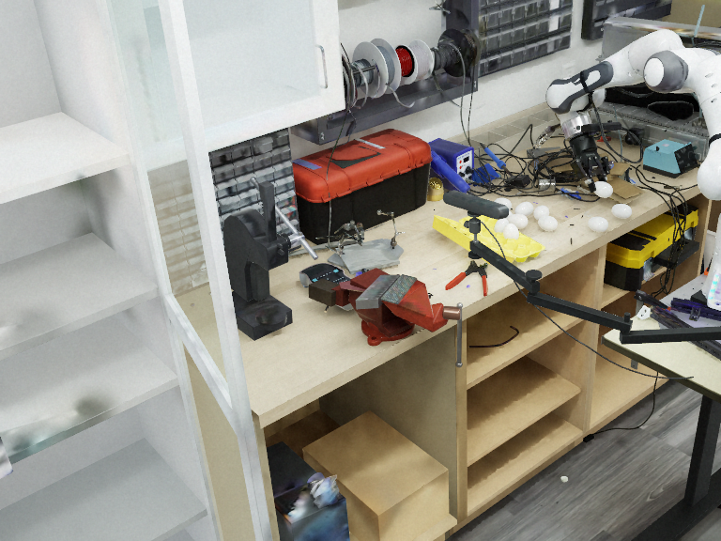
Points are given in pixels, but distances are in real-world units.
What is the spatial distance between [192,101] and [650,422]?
8.169 feet

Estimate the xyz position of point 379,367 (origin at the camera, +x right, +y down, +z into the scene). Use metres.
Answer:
(0.061, 0.308, 2.628)

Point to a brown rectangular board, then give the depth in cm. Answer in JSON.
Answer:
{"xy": [617, 182], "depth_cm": 269.0}

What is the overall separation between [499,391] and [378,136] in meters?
0.952

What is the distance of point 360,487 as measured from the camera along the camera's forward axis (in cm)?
246.4

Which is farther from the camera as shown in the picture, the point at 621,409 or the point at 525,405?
the point at 621,409

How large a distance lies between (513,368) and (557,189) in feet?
2.141

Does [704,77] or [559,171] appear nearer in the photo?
[704,77]

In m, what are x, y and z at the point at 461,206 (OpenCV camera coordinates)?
(0.228, -0.145, 1.877)

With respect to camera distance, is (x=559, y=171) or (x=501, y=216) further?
(x=559, y=171)

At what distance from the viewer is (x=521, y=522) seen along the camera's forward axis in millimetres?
2738

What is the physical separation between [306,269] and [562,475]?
127.5cm

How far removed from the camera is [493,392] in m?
2.827

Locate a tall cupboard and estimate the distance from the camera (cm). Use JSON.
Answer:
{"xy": [184, 248], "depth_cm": 155.3}

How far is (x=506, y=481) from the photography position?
8.910 feet

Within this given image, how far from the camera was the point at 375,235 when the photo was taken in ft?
8.411

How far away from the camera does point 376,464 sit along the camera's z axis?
8.352 ft

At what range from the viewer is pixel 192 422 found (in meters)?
2.084

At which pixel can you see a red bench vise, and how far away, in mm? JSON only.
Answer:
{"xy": [372, 292], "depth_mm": 1964}

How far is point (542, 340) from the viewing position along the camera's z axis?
100.63 inches
